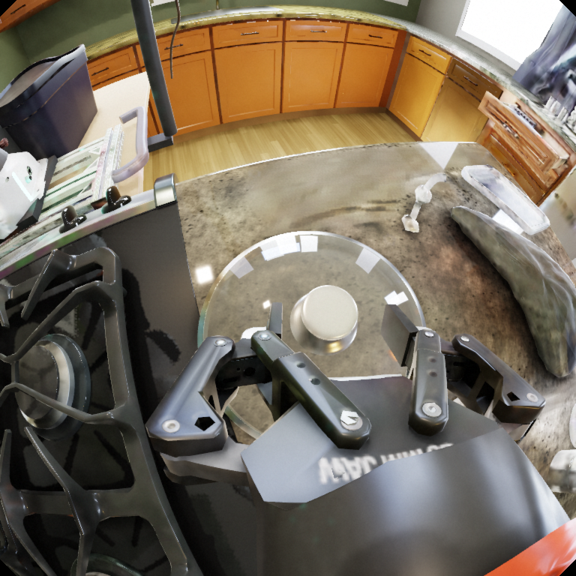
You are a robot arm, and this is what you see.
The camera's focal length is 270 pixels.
<question>Say which is more distant from the camera: the surface at (386, 434) or the stove knob at (112, 196).
1) the stove knob at (112, 196)
2) the surface at (386, 434)</question>
<answer>1) the stove knob at (112, 196)</answer>
<question>What's the depth to the dark cloth at (492, 238)?
1) 44.4 centimetres
2) 77.8 centimetres
3) 14.5 centimetres
4) 25.4 centimetres</question>
<answer>4) 25.4 centimetres</answer>
<question>quick q: the surface at (148, 284) farther from cam than the surface at (231, 23)?
1) Yes
2) No</question>
<answer>2) No</answer>
<question>What's the length of the vector from the grate at (148, 506) to the stove knob at (112, 196)?
1) 63.4 centimetres
2) 33.4 centimetres
3) 17.6 centimetres
4) 9.3 centimetres</question>
<answer>2) 33.4 centimetres</answer>
<question>Please report the distance between the lens and the grate at (148, 506).
1) 7.1 centimetres
2) 12.8 centimetres
3) 3.9 centimetres</question>
<answer>2) 12.8 centimetres</answer>
<question>The surface at (196, 313): less than 40 centimetres from camera?
1) Yes
2) No</question>
<answer>1) Yes</answer>
